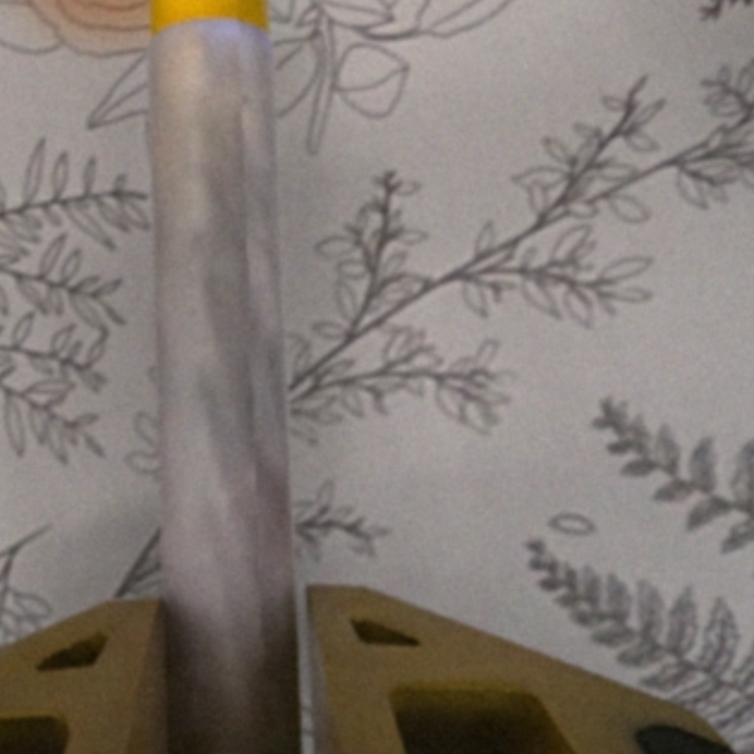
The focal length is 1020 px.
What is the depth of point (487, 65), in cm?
13.1
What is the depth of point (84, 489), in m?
0.140
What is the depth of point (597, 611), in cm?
13.1
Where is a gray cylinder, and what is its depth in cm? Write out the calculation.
Location: (209, 44)
Endpoints: (158, 461), (289, 457)
Size in pixels = √((289 - 158)² + (461 - 457)²) = 131 px
Physical size ≈ 1.2 cm
Depth = focal length × physical size / size in pixels = 1020 × 1.2 / 131 = 9.3 cm
